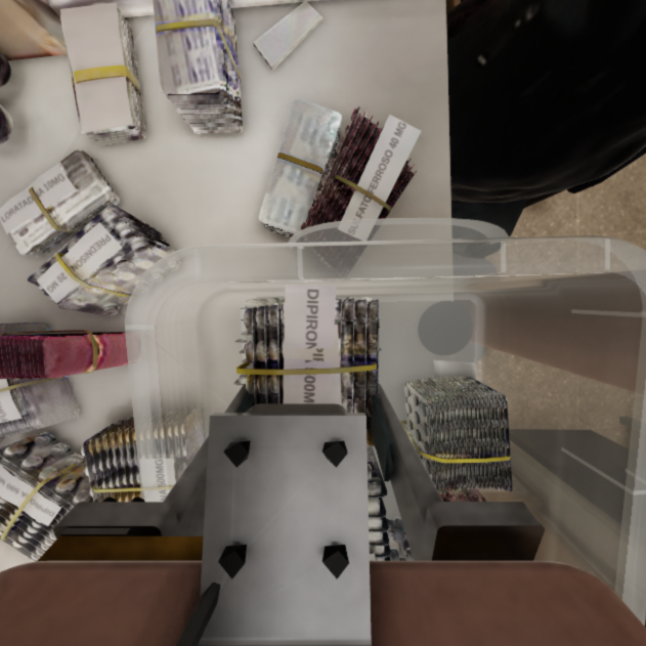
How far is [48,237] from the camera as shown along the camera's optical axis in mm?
208

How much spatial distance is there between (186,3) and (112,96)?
86 mm

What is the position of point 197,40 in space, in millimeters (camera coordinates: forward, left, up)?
(168, 87, 196)

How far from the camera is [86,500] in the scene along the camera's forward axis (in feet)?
0.701

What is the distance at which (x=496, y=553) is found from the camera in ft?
0.213

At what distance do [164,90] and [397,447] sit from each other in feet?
0.873

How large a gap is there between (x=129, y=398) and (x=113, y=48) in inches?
11.36

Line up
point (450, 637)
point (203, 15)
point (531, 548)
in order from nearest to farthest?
point (450, 637) → point (531, 548) → point (203, 15)

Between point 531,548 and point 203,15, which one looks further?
point 203,15

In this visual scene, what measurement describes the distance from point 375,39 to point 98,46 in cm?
21.8

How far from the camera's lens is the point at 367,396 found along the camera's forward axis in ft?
0.430

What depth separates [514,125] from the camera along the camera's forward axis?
10.54 inches

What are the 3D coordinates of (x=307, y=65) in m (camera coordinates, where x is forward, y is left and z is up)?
(0.205, 0.013, 0.218)

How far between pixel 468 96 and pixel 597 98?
0.397ft

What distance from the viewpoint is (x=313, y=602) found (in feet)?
0.128

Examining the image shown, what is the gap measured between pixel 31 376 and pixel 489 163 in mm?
496

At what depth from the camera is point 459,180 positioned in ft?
1.179

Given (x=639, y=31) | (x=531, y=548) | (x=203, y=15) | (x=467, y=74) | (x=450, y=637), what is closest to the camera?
(x=450, y=637)

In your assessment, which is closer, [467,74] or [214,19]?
[214,19]

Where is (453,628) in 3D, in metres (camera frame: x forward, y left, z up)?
(0.043, -0.022, -0.052)

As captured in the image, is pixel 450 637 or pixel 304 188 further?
pixel 304 188

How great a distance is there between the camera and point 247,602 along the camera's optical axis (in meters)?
0.039

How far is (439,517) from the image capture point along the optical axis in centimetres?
6.4
